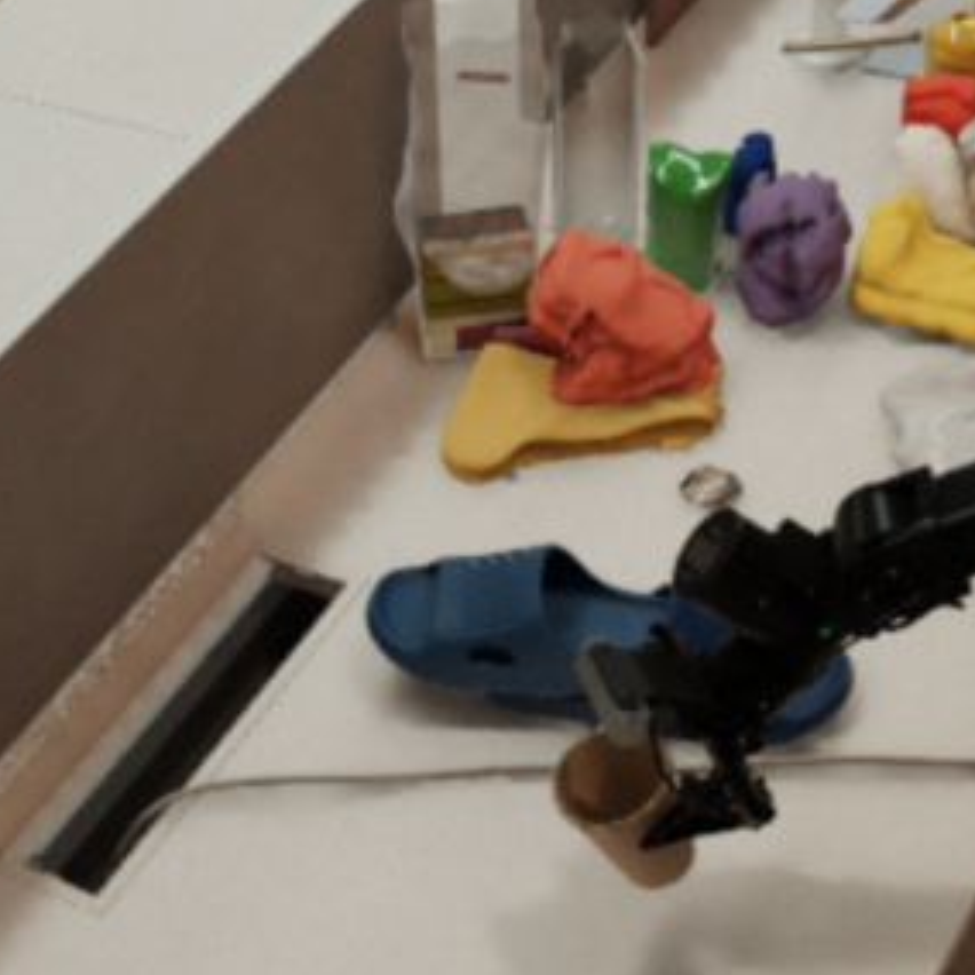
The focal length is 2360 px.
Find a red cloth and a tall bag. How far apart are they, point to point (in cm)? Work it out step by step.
Red cloth: at (588, 279), depth ~ 197.9 cm
Tall bag: at (496, 193), depth ~ 200.7 cm
Difference in the image plane ~ 10.8 cm
Depth difference = 200.7 - 197.9 = 2.8 cm
Distance = sqrt(difference in the image plane**2 + depth difference**2) = sqrt(10.8**2 + 2.8**2) = 11.2 cm
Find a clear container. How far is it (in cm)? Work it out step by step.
Position in the image: (581, 128)
Edge pixels: (552, 128), (641, 128)
Size in the image = 641 - 552 = 89 px
Actual size ~ 7.8 cm
Distance from the camera = focal length * actual size / size in the image = 2360 * 7.8 / 89 = 206.8 cm
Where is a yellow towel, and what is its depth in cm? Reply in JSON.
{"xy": [959, 300], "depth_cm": 205.0}
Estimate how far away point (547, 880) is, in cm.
170.3
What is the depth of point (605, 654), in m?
1.49
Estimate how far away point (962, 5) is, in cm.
243.2
